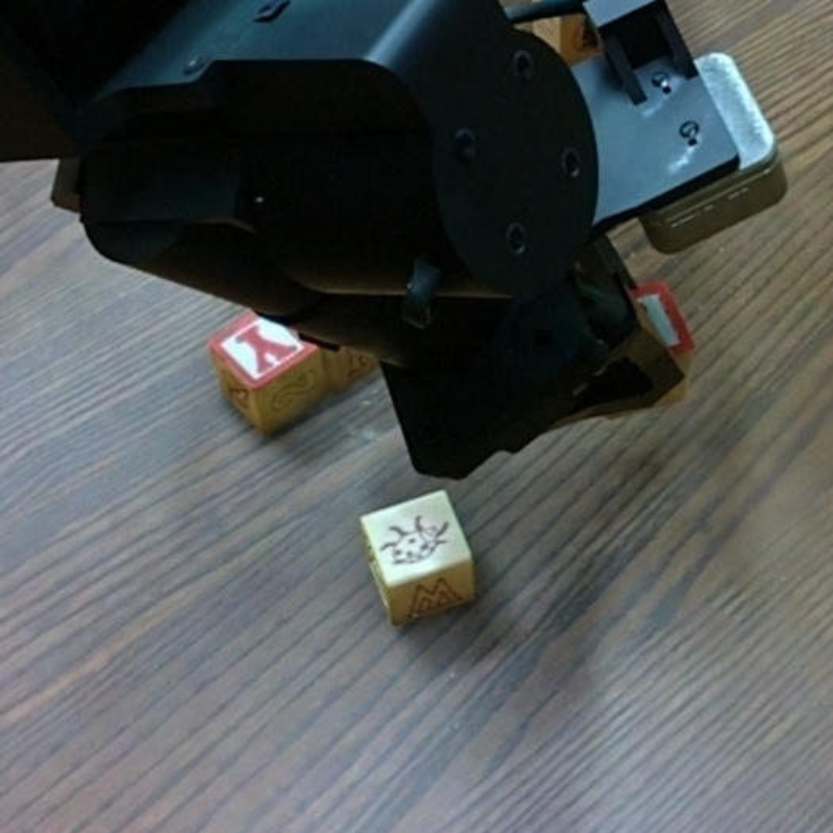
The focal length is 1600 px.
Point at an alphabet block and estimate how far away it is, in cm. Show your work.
Pixel: (274, 371)
Opposite edges: (238, 321), (300, 414)
Size in the image = √((300 - 238)² + (414 - 321)²) = 112 px
Real size ≈ 4.2 cm
Distance from the camera = focal length · real size / size in the image = 1600 · 4.2 / 112 = 60.0 cm
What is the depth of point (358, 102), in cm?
32.5
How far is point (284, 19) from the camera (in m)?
0.340
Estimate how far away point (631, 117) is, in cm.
43.4
